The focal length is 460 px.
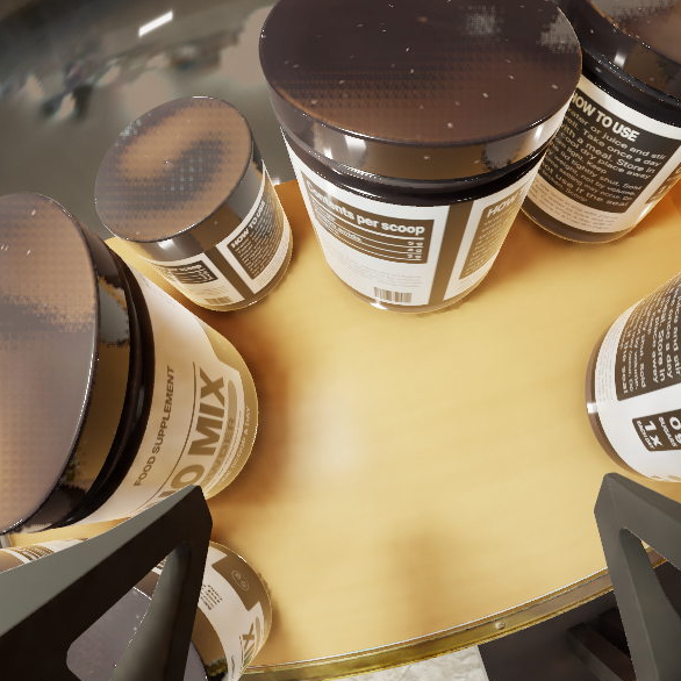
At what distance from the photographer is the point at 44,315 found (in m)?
0.123

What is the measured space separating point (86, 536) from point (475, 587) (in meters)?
0.271

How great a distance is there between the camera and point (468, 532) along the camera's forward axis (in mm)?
259

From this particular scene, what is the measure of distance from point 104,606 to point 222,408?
0.156m

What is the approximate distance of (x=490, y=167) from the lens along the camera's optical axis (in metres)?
0.136

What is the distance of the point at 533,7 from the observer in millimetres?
135

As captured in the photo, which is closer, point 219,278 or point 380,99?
point 380,99

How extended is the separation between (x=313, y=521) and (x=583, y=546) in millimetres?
174

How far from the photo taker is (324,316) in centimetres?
30.2

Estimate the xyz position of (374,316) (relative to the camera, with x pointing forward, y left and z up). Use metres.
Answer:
(0.299, -0.022, 0.016)

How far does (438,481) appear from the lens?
0.882 feet

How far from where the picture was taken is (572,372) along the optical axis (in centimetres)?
27.4

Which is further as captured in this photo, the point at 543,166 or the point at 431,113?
the point at 543,166

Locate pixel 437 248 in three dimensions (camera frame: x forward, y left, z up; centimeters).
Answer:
(19.2, -4.2, 4.0)

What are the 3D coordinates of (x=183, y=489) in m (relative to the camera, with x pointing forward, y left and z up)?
(0.103, 0.039, -0.036)

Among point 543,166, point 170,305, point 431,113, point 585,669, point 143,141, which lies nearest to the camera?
point 431,113

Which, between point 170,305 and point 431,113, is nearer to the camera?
point 431,113

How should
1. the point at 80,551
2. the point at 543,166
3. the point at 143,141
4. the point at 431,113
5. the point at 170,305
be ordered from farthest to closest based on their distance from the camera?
the point at 543,166 → the point at 143,141 → the point at 170,305 → the point at 431,113 → the point at 80,551

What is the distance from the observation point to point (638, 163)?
7.44 inches

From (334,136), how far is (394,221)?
0.161 feet

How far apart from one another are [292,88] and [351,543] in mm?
247

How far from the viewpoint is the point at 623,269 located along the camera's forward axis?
28.6cm

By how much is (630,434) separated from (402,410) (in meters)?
0.137
